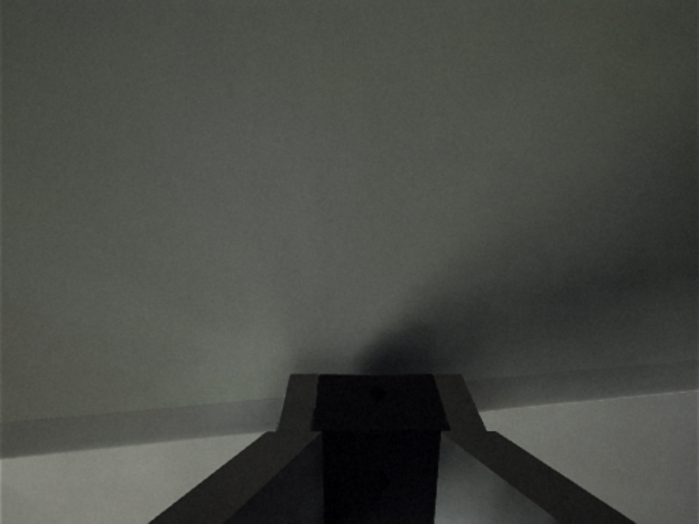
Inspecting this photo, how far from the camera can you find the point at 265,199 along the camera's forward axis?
7.5cm

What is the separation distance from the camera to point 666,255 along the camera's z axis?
0.286 ft

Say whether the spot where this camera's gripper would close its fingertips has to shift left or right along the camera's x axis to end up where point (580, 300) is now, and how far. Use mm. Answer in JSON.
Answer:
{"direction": "right", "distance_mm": 39}

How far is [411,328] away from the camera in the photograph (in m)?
0.085

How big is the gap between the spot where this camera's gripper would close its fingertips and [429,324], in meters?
0.018

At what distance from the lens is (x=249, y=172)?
7.4 centimetres

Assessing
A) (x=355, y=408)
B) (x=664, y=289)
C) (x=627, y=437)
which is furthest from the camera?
(x=627, y=437)

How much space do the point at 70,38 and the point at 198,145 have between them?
0.072 feet

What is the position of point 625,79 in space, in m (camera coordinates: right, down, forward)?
(0.046, -0.030, 0.077)

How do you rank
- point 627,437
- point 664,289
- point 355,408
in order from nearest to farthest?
point 355,408 < point 664,289 < point 627,437

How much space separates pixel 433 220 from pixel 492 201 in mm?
11

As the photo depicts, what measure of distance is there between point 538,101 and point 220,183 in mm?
53

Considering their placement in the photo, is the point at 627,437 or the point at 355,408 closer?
the point at 355,408

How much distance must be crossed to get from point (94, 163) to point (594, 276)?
8.7 cm

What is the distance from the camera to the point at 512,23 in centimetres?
7.2

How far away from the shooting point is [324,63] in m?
0.071

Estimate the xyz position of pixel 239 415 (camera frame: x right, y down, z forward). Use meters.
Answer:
(-0.020, 0.028, 0.086)

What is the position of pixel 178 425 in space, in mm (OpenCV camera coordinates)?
(-31, 30, 85)

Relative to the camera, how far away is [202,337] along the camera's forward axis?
0.265 feet

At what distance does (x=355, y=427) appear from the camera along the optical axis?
0.064m

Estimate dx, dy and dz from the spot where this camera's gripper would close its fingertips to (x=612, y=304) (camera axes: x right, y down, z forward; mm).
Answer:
(46, -17, 4)

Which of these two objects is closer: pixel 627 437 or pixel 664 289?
pixel 664 289

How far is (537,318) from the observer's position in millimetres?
88

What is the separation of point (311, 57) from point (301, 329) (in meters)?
0.044

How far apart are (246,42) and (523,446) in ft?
1.062

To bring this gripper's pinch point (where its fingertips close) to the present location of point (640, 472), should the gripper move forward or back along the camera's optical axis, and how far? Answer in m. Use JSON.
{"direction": "forward", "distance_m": 0.266}
